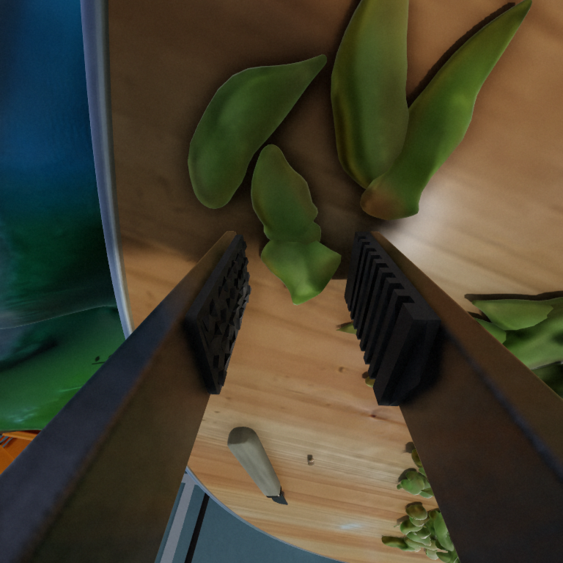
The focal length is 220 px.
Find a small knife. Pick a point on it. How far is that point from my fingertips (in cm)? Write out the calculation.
Where the fingertips would meet: at (300, 265), depth ~ 7.2 cm
Small knife: at (257, 470), depth ~ 16.0 cm
Ahead = object depth - fingertip depth = 16.0 - 7.2 = 8.8 cm
Right of the fingertips ~ -2.4 cm
Down from the fingertips ~ 14.4 cm
Straight-line distance = sqrt(ahead**2 + right**2 + down**2) = sqrt(8.8**2 + (-2.4)**2 + 14.4**2) = 17.0 cm
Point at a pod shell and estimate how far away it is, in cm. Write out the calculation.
Pixel: (286, 265)
Edge pixels: (288, 241), (323, 288)
Size in the image = sqrt((323 - 288)**2 + (288 - 241)**2) = 59 px
Real size ~ 1.9 cm
Distance = focal length * real size / size in the image = 220 * 1.9 / 59 = 7.1 cm
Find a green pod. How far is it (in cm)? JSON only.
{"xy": [211, 169], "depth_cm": 5.8}
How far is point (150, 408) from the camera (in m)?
0.027
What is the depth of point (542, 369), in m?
0.084
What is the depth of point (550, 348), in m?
0.080
